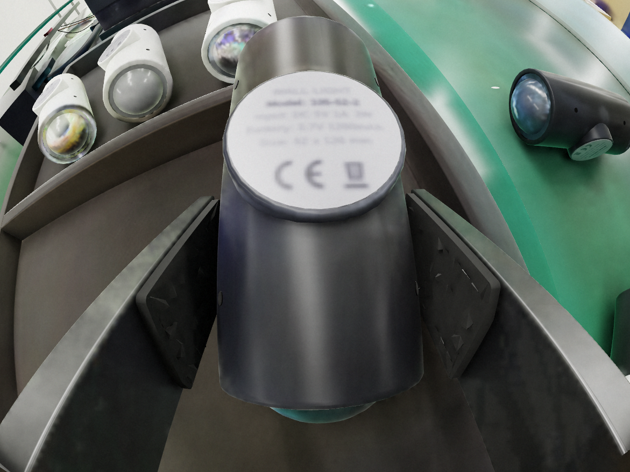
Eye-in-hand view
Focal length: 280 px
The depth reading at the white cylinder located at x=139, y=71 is fourteen centimetres.
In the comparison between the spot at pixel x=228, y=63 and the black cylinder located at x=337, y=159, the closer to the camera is the black cylinder located at x=337, y=159.
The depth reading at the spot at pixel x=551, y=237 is twelve centimetres.
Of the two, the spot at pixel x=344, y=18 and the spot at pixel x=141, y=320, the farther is the spot at pixel x=344, y=18.
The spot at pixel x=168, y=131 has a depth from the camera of thirteen centimetres.
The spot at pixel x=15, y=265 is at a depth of fourteen centimetres.
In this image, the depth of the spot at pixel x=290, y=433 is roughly nine centimetres.
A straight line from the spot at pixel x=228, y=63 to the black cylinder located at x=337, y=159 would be fifteen centimetres long.
